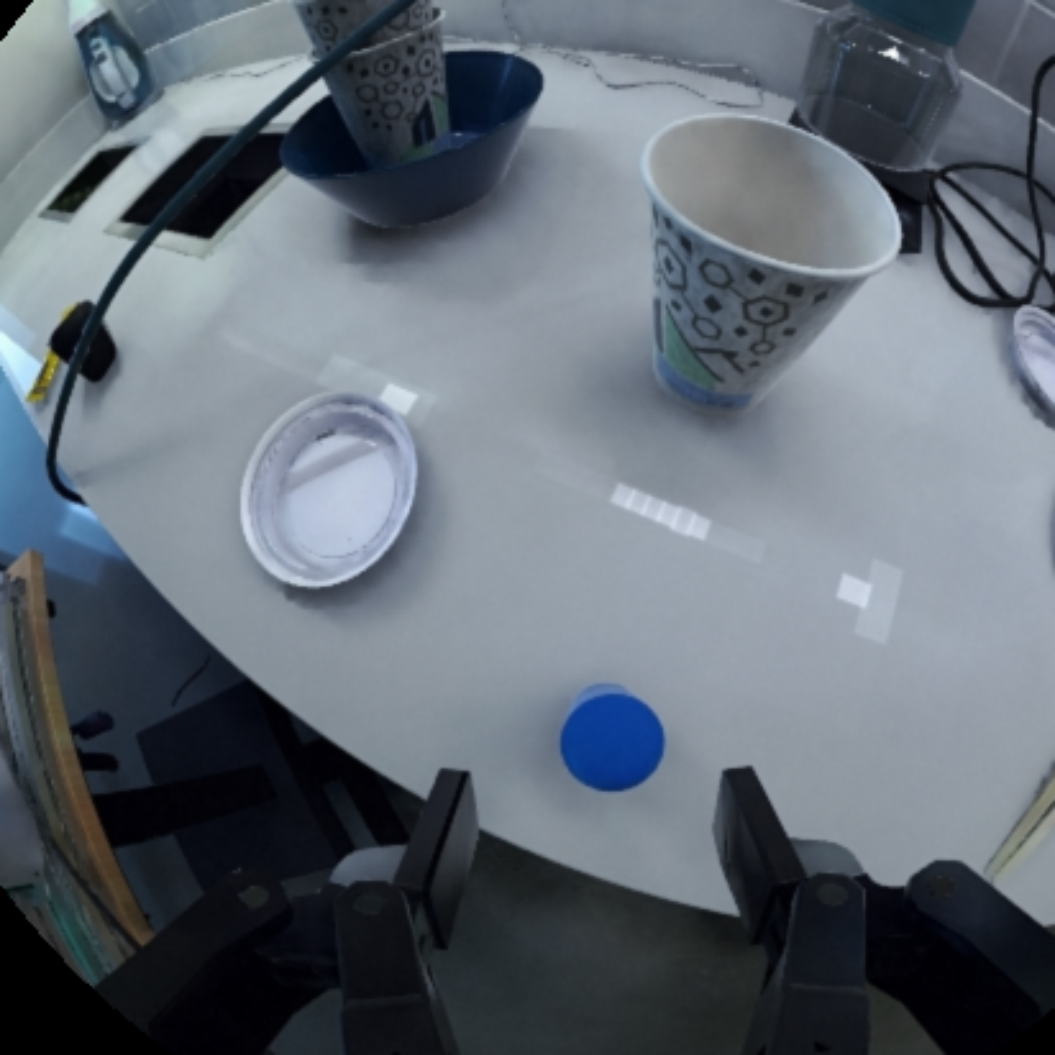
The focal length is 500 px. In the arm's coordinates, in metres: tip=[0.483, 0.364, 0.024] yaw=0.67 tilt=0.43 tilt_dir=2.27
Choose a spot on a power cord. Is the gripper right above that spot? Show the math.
Power cord: pixel (1015, 300)
Where the gripper would land: (594, 773)
Gap right in the picture ≈ 0.307 m
Gap up in the picture ≈ 0.238 m
Picture right, in the arm's axes = (cos(yaw), sin(yaw)) = (cos(0.67), sin(0.67)) = (0.784, 0.621)
Picture up, in the arm's axes = (-sin(yaw), cos(yaw)) = (-0.621, 0.784)
Move = gap right × picture right + gap up × picture up = 0.307 × (0.784, 0.621) + 0.238 × (-0.621, 0.784) = (0.093, 0.377) m
Target = tip + move = (0.483, 0.364) + (0.093, 0.377) = (0.576, 0.741) m
Distance to move = √(0.093² + 0.377²) = 0.388 m
Lined up (within 0.02 m)? 0.388 ≥ 0.02, so no
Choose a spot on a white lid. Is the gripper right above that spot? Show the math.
White lid: pixel (326, 508)
Where the gripper would land: (594, 773)
Gap right in the picture ≈ -0.125 m
Gap up in the picture ≈ 0.094 m
Picture right, in the arm's axes = (cos(yaw), sin(yaw)) = (cos(0.67), sin(0.67)) = (0.784, 0.621)
Picture up, in the arm's axes = (-sin(yaw), cos(yaw)) = (-0.621, 0.784)
Move = gap right × picture right + gap up × picture up = -0.125 × (0.784, 0.621) + 0.094 × (-0.621, 0.784) = (-0.156, -0.004) m
Target = tip + move = (0.483, 0.364) + (-0.156, -0.004) = (0.327, 0.360) m
Distance to move = √((-0.156)² + (-0.004)²) = 0.156 m
Lined up (within 0.02 m)? 0.156 ≥ 0.02, so no
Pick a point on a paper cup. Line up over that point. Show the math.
Paper cup: pixel (805, 241)
Where the gripper would land: (594, 773)
Gap right in the picture ≈ 0.090 m
Gap up in the picture ≈ 0.189 m
Picture right, in the arm's axes = (cos(yaw), sin(yaw)) = (cos(0.67), sin(0.67)) = (0.784, 0.621)
Picture up, in the arm's axes = (-sin(yaw), cos(yaw)) = (-0.621, 0.784)
Move = gap right × picture right + gap up × picture up = 0.090 × (0.784, 0.621) + 0.189 × (-0.621, 0.784) = (-0.047, 0.204) m
Target = tip + move = (0.483, 0.364) + (-0.047, 0.204) = (0.436, 0.568) m
Distance to move = √((-0.047)² + 0.204²) = 0.209 m
Lined up to begin with (within 0.02 m)? 0.209 ≥ 0.02, so no
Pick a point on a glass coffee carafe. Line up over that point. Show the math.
Glass coffee carafe: pixel (887, 49)
Where the gripper would land: (594, 773)
Gap right in the picture ≈ 0.194 m
Gap up in the picture ≈ 0.359 m
Picture right, in the arm's axes = (cos(yaw), sin(yaw)) = (cos(0.67), sin(0.67)) = (0.784, 0.621)
Picture up, in the arm's axes = (-sin(yaw), cos(yaw)) = (-0.621, 0.784)
Move = gap right × picture right + gap up × picture up = 0.194 × (0.784, 0.621) + 0.359 × (-0.621, 0.784) = (-0.071, 0.402) m
Target = tip + move = (0.483, 0.364) + (-0.071, 0.402) = (0.412, 0.766) m
Distance to move = √((-0.071)² + 0.402²) = 0.408 m
Lined up to begin with (within 0.02 m)? 0.408 ≥ 0.02, so no
